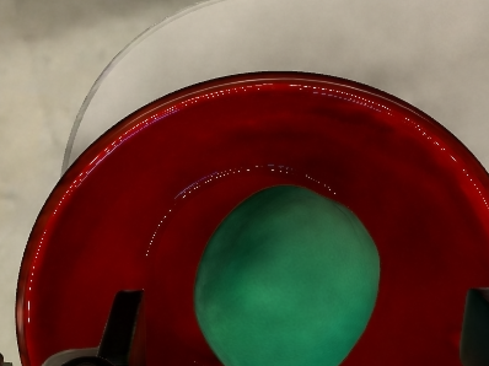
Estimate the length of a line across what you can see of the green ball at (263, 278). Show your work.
Actual span ≈ 5.7 cm
Opposite edges: (204, 248), (365, 329)
Apparent span = √((365 − 204)² + (329 − 248)²) = 180 px
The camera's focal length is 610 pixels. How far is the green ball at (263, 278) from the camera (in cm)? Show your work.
Depth = focal length × actual span ÷ apparent span = 610 × 5.7 ÷ 180 = 19.3 cm
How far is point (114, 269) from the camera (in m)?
0.228
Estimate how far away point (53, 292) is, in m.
0.200
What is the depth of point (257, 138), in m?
0.212
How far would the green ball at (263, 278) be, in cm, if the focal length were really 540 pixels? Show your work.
Depth = focal length × actual span ÷ apparent span = 540 × 5.7 ÷ 180 = 17.1 cm
